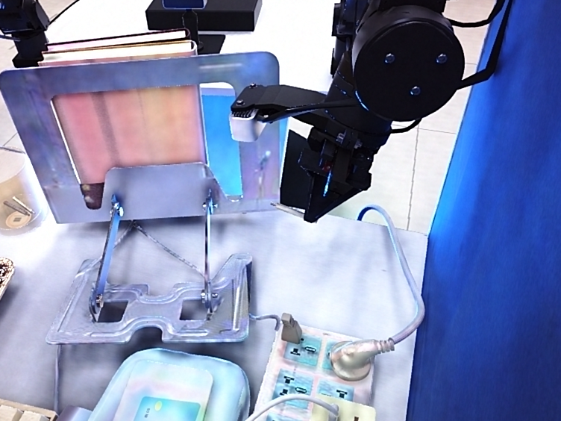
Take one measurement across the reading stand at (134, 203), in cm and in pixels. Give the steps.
Physical span ≈ 27.8 cm
Opposite edges: (50, 210), (279, 193)
Span in pixels = √((279 − 50)² + (210 − 193)²) = 230 px
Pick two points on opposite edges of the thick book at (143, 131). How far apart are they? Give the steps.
Physical span ≈ 15.3 cm
Opposite edges: (64, 139), (204, 125)
Span in pixels = √((204 − 64)² + (139 − 125)²) = 141 px
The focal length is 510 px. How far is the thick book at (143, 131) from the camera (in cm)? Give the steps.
Distance = focal length × physical span ÷ span in pixels = 510 × 15.3 ÷ 141 = 55.3 cm
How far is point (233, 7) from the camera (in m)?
1.041
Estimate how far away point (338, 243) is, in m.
0.612
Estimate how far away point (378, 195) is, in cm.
176.6
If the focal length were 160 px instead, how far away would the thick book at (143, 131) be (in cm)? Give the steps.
Distance = focal length × physical span ÷ span in pixels = 160 × 15.3 ÷ 141 = 17.4 cm
